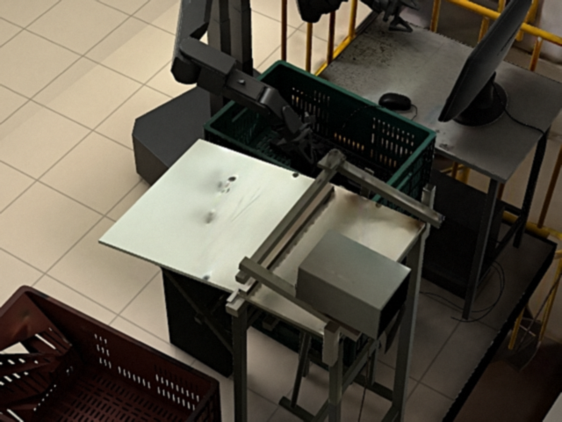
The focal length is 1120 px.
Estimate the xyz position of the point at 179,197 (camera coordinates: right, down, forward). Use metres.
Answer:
(-0.281, -0.038, 3.107)

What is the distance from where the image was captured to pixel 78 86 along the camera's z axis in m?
4.826

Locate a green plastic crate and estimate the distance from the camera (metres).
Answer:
(338,113), 3.585 metres

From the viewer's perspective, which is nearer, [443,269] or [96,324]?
[96,324]

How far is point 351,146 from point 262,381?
2.819 ft

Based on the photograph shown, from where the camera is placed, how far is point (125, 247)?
298.3 cm

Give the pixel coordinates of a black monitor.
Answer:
(475,105)

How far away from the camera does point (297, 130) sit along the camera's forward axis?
3.324 metres

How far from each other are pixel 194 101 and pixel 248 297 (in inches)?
67.57

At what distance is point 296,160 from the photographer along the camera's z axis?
335.1 centimetres

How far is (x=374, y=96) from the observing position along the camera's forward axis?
3646 mm

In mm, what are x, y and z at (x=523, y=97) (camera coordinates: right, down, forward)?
(790, -370, 3648)

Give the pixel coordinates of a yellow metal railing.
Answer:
(533, 31)

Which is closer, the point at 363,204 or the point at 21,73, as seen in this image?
the point at 363,204

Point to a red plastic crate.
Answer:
[140, 362]

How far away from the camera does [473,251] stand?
3.855 m

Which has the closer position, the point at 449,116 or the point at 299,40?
the point at 449,116

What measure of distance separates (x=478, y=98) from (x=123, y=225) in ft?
4.086

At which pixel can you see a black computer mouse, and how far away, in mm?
[400, 104], 3581 mm

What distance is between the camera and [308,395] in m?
3.780

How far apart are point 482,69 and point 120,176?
1.727 metres

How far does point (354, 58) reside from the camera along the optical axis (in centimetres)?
377.3

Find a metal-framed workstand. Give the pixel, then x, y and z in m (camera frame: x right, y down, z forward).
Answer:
[289, 269], at (0.022, 0.151, 2.908)
